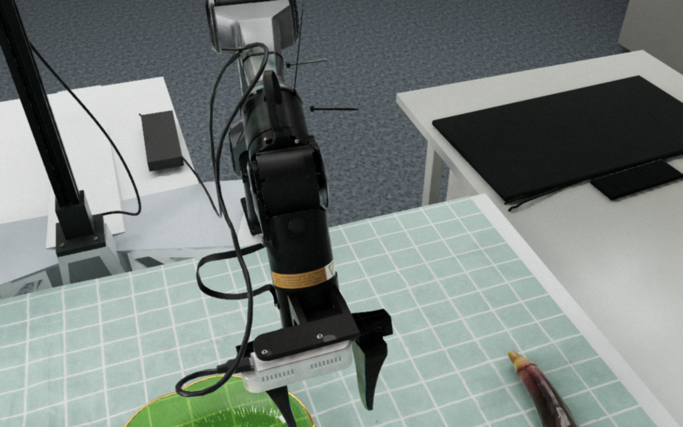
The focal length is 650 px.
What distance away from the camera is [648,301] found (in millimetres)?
957

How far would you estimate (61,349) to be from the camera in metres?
0.859

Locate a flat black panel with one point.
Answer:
(533, 163)

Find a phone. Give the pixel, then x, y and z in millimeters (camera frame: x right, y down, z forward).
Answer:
(646, 177), at (555, -65, 1180)

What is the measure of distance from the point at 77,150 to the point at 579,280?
3.212 ft

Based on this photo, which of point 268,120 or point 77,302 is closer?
point 268,120

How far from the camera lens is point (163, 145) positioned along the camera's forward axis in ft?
4.179

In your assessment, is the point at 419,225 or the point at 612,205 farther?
the point at 612,205

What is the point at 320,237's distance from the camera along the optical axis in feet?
1.817

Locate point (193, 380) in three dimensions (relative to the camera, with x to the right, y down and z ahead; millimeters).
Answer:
(-187, 211, 818)

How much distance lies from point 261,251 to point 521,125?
625mm

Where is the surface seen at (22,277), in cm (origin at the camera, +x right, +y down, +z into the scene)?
(-49.7, 10.0, 101.0)

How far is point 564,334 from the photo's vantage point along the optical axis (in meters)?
0.874

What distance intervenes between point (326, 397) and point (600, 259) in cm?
51.1

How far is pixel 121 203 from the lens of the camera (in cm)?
116.7

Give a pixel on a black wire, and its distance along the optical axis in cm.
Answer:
[90,115], 99.2 cm

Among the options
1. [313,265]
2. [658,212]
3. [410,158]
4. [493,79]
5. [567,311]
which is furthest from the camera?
[410,158]

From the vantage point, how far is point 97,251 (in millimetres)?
1021

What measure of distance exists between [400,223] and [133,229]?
454 mm

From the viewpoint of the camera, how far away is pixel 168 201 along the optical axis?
1151 mm
